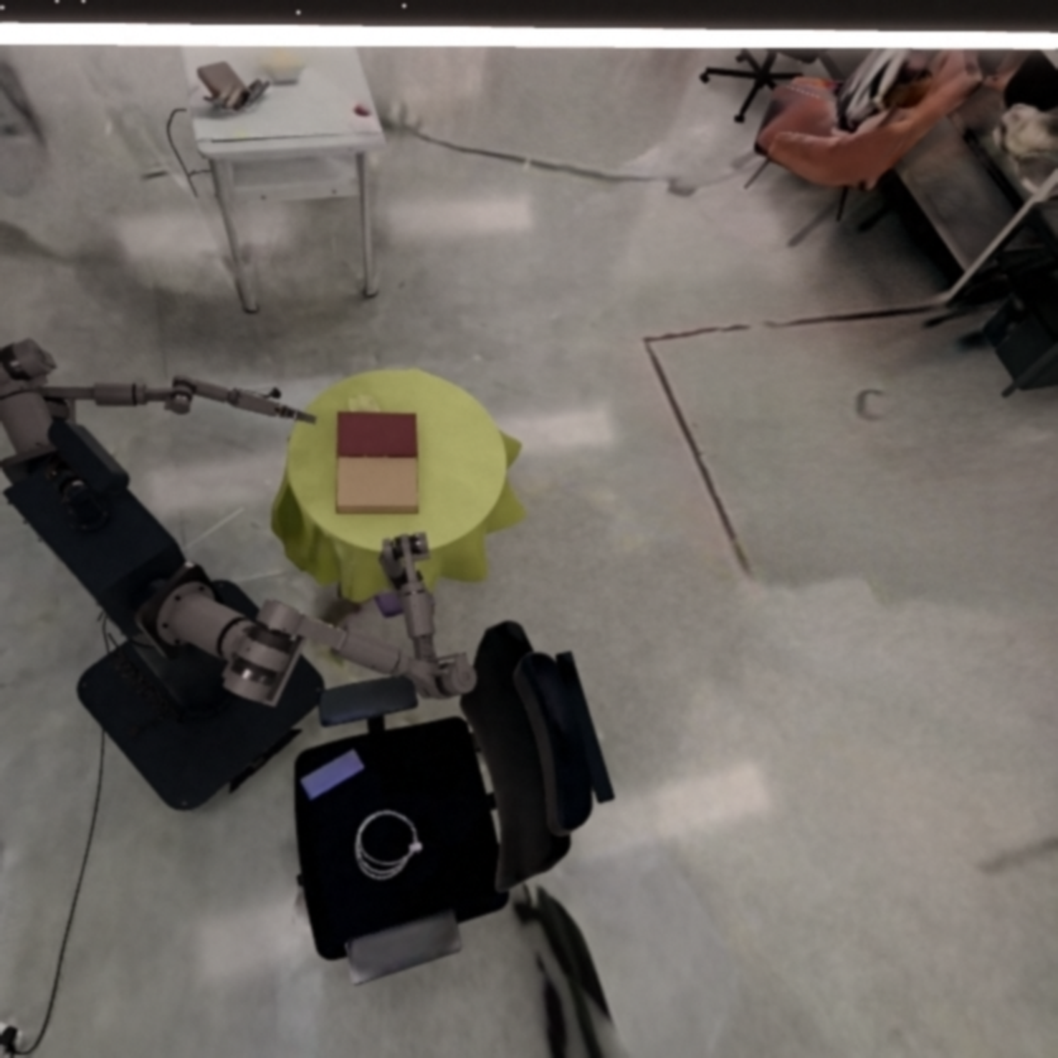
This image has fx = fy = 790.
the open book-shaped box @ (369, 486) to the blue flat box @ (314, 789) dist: 2.6 feet.
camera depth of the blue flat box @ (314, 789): 6.6 feet.
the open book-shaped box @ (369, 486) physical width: 0.7 feet.
